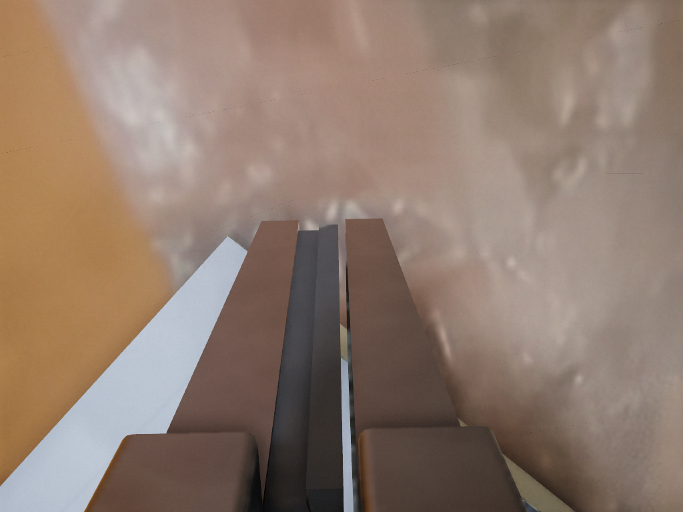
What does the arm have to do, in the gripper's frame, to bring its fingertips to the spot at pixel x=123, y=308? (in centimetres) Format: JSON Use signs: + is right and down and forward.
Answer: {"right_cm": -3.8, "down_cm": 2.6, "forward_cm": 4.5}
how much do we translate the arm in the plane normal to the approach direction to target the spot at pixel x=128, y=31
(in centimetres) Format: JSON Positive means right and down.
Answer: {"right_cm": -3.1, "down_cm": -2.3}
Give the along-axis distance from the fingertip plane to the spot at pixel x=137, y=133. (in centimetres) Format: JSON
Answer: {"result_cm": 4.5}
Looking through the gripper camera, what's the vertical distance between the gripper's aim line and the spot at pixel x=137, y=133? (in centimetres) Format: JSON Use signs: + is down.
Answer: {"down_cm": -0.7}
lateral offset of the spot at pixel x=137, y=133 from the gripper fingers? (in centimetres) Format: JSON Use signs: + is right.
Answer: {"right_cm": -3.1}
